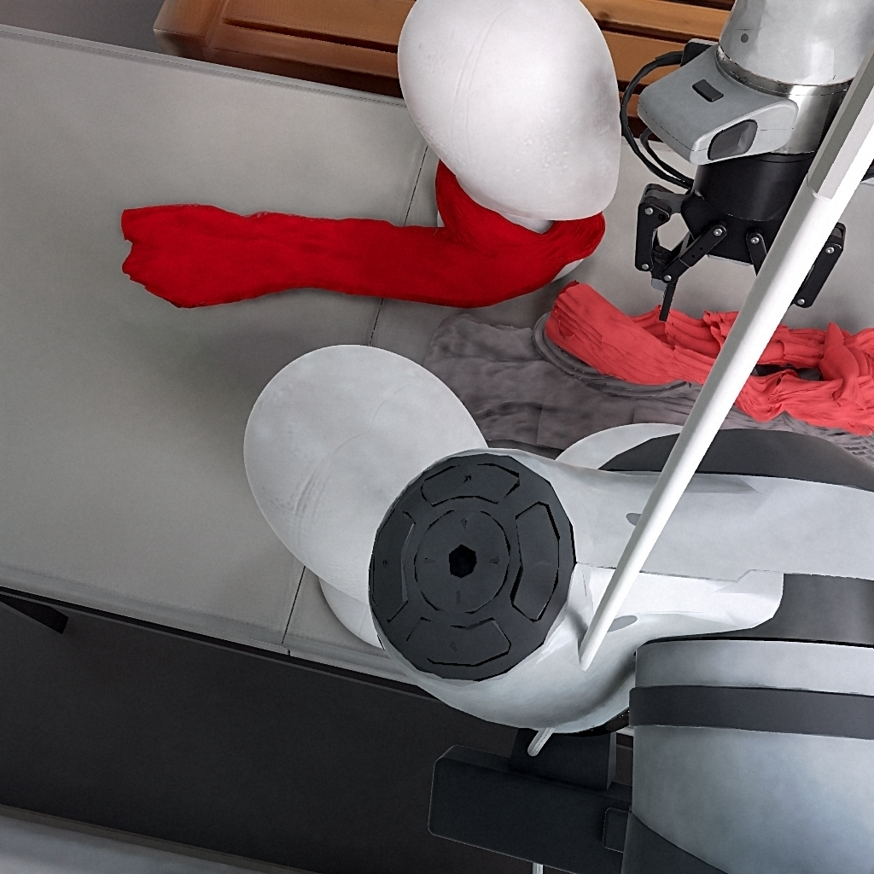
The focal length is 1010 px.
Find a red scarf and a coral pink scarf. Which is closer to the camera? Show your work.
Red scarf: pixel (186, 276), depth ≈ 101.5 cm
Coral pink scarf: pixel (653, 346), depth ≈ 88.5 cm
Compare the depths: 88.5 < 101.5
Answer: coral pink scarf
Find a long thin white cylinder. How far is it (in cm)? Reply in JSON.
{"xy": [702, 421], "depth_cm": 14.8}
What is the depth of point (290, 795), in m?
1.504
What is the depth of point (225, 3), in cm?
142.8
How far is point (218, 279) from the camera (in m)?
1.013
